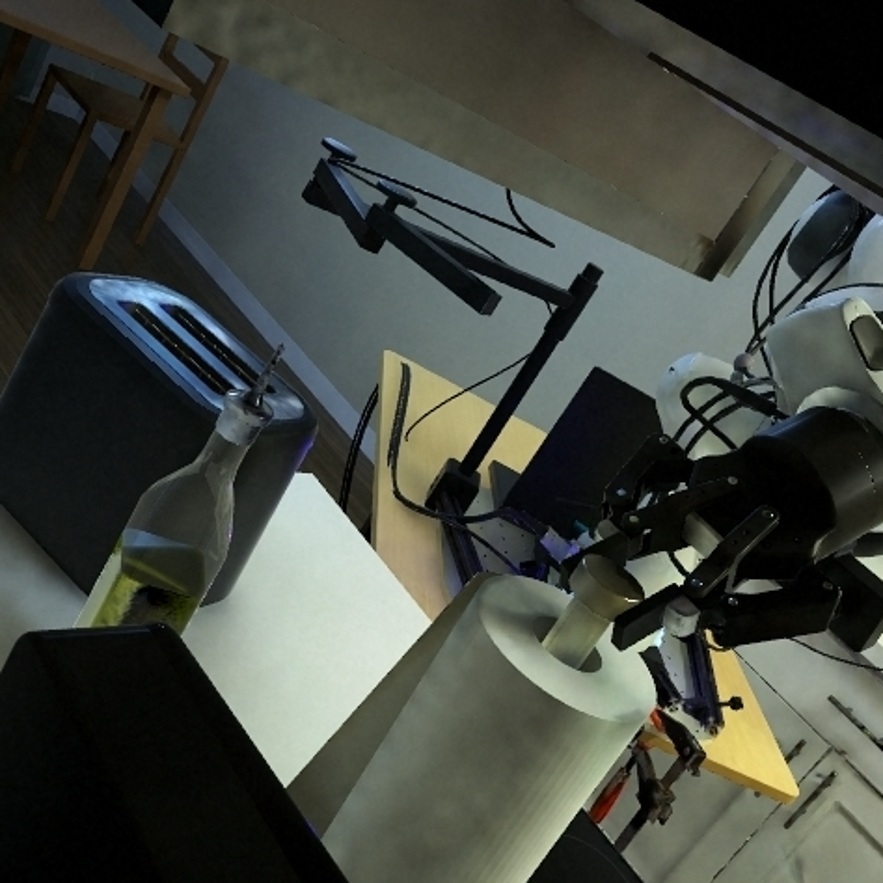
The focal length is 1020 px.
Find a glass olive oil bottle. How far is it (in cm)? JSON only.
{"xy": [183, 561], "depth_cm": 64.4}
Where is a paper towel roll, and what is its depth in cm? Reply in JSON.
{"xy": [606, 587], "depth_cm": 47.4}
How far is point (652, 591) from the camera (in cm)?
133.3
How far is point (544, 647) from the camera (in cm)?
50.0
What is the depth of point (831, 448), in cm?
52.1
